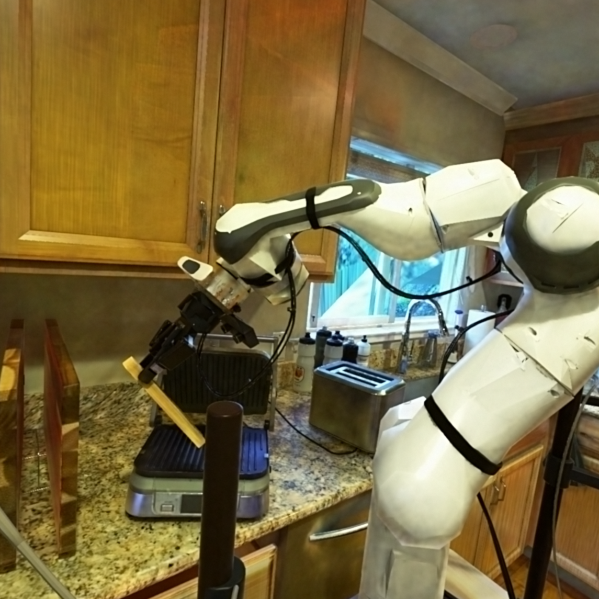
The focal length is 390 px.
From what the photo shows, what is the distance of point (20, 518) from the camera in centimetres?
76.1

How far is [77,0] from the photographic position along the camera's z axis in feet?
2.431

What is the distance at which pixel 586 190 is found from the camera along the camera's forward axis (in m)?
0.373

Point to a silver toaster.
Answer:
(350, 408)

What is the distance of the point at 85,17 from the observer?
0.753m

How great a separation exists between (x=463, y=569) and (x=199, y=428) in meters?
0.675

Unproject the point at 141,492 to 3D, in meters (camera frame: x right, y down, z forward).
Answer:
(-0.316, 0.384, 0.774)

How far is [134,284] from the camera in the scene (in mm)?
1194

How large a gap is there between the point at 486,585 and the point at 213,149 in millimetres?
1115

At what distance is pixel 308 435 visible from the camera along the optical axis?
1201 millimetres

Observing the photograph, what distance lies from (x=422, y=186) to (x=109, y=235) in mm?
670

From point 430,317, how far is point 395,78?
4.281 feet

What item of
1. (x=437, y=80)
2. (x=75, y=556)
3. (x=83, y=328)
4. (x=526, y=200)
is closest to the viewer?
(x=526, y=200)

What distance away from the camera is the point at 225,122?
94.1cm

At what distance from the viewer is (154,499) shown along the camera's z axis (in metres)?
0.773

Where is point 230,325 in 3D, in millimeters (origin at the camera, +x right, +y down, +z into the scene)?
(-132, 48, 736)

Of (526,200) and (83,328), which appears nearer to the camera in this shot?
(526,200)

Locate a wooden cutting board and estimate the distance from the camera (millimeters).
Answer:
(63, 452), 637 millimeters

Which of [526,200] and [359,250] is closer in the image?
[526,200]
